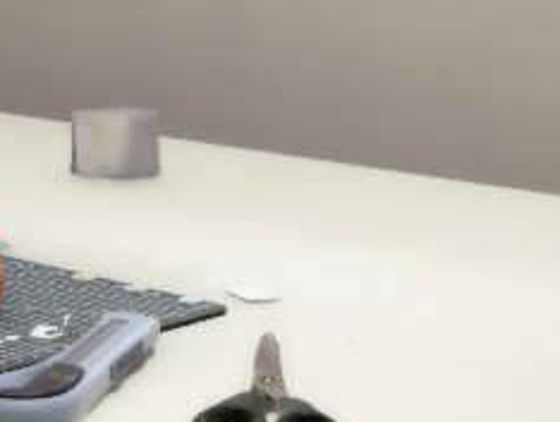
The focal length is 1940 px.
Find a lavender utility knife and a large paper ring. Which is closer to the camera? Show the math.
Lavender utility knife: at (99, 356), depth ≈ 78.4 cm
Large paper ring: at (135, 142), depth ≈ 122.8 cm
Compare the depths: 78.4 < 122.8
Closer to the camera: lavender utility knife
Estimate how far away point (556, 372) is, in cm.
82.9
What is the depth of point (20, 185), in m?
1.206
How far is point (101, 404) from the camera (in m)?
0.766
